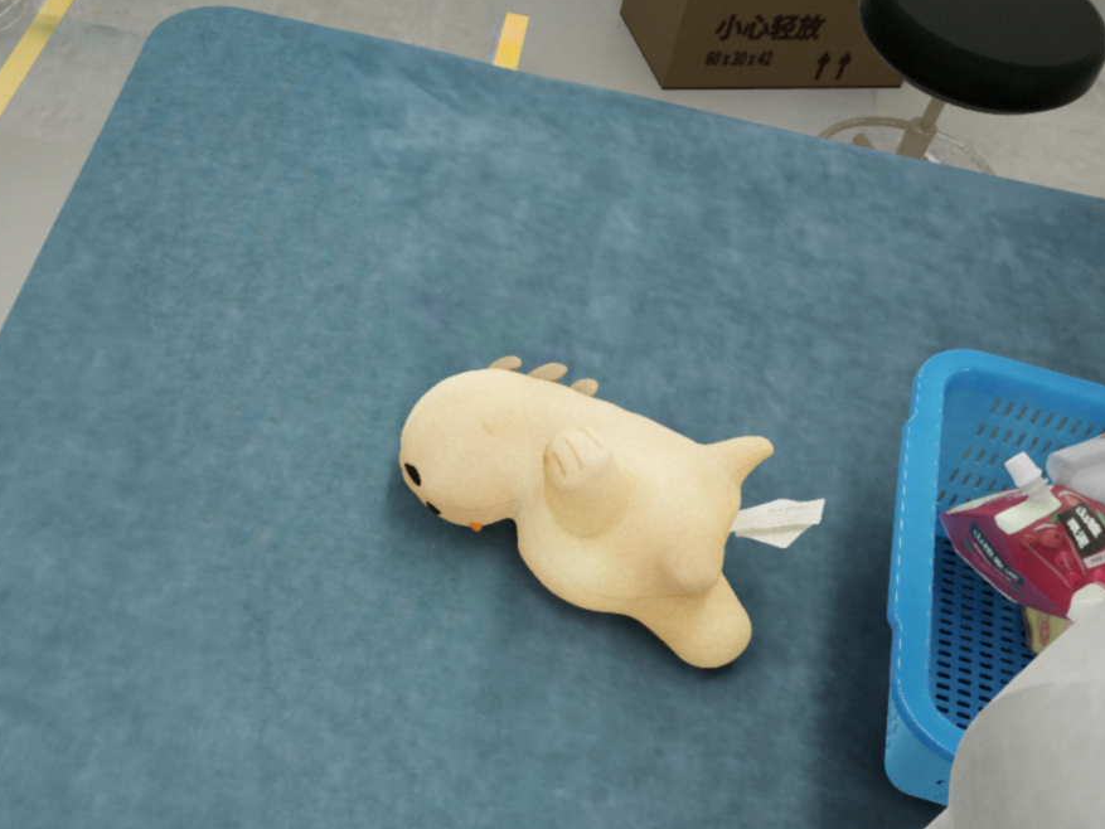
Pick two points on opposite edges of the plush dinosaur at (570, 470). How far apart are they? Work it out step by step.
True size ≈ 18.4 cm
Endpoints: (423, 396), (724, 549)
Apparent size = sqrt((724 - 423)^2 + (549 - 396)^2) = 338 px
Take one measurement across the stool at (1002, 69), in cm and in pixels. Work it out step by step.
True size ≈ 32.4 cm
Endpoints: (862, 28), (1084, 94)
Apparent size = sqrt((1084 - 862)^2 + (94 - 28)^2) = 232 px
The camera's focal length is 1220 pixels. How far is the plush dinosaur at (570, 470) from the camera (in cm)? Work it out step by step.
Distance from the camera = focal length * true size / apparent size = 1220 * 18.4 / 338 = 66.4 cm
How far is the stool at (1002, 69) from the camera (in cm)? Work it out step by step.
Distance from the camera = focal length * true size / apparent size = 1220 * 32.4 / 232 = 170.4 cm
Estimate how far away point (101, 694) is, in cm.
61.5
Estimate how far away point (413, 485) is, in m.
0.67
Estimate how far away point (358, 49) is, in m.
0.95
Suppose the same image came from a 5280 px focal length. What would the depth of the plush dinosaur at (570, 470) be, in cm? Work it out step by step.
Distance from the camera = focal length * true size / apparent size = 5280 * 18.4 / 338 = 287.4 cm
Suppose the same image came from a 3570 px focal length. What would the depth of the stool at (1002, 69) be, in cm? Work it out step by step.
Distance from the camera = focal length * true size / apparent size = 3570 * 32.4 / 232 = 498.6 cm
